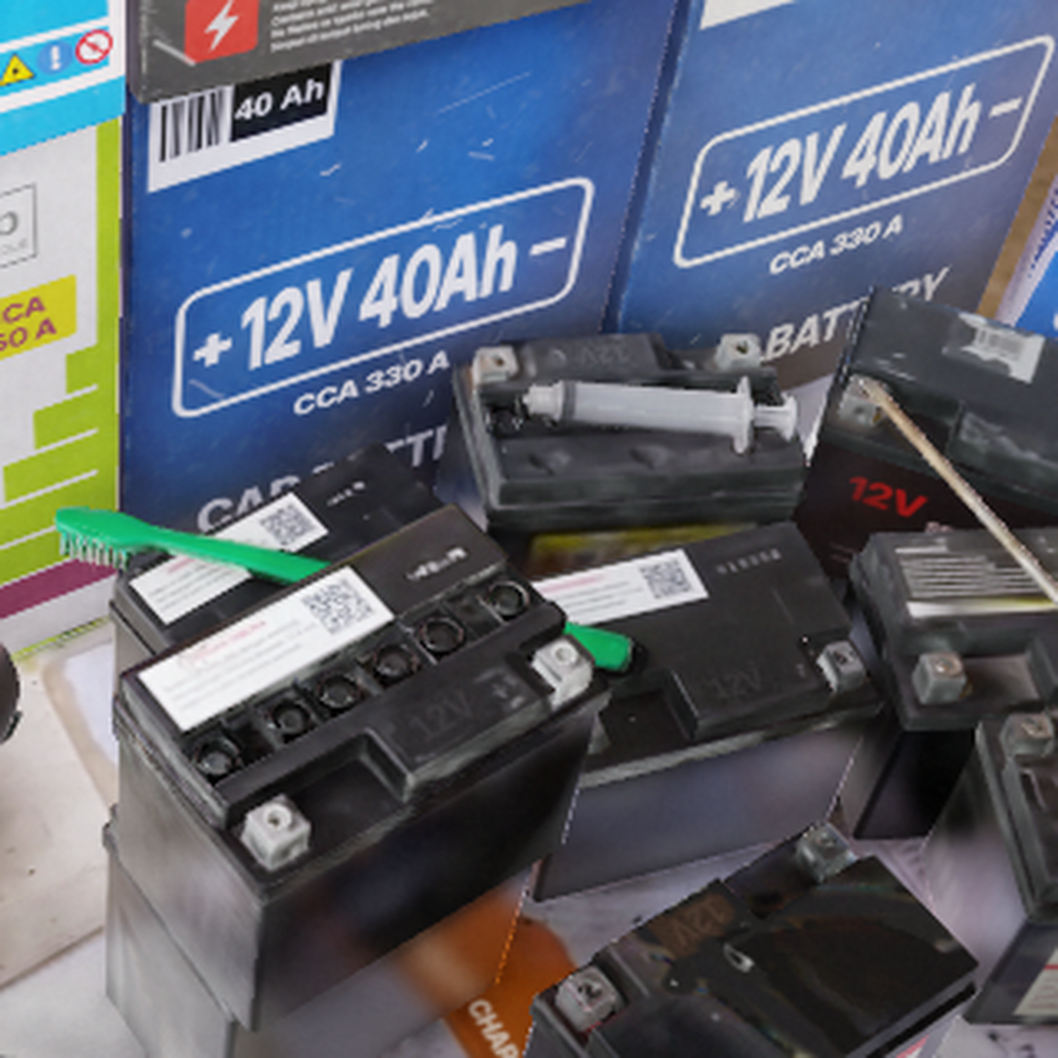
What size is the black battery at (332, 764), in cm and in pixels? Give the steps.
Actual size ≈ 13.7 cm
Endpoints: (139, 883), (568, 620)
Size in the image = √((568 − 139)² + (883 − 620)²) = 503 px
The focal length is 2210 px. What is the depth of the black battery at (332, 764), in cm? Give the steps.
Depth = focal length × actual size / size in the image = 2210 × 13.7 / 503 = 60.2 cm
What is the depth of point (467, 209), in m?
0.755
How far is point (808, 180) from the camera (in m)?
0.822
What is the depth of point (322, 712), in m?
0.561
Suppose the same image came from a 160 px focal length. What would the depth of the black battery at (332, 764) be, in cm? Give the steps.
Depth = focal length × actual size / size in the image = 160 × 13.7 / 503 = 4.4 cm
